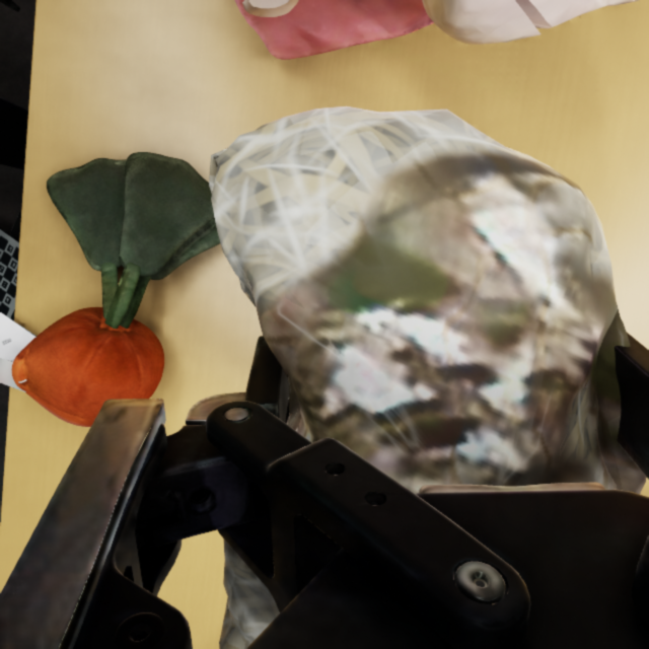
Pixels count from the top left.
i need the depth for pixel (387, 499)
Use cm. It's roughly 8.6 cm from the lens.
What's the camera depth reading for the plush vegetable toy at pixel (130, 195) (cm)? About 40.2 cm.
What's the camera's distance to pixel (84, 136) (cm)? It's about 42.1 cm away.
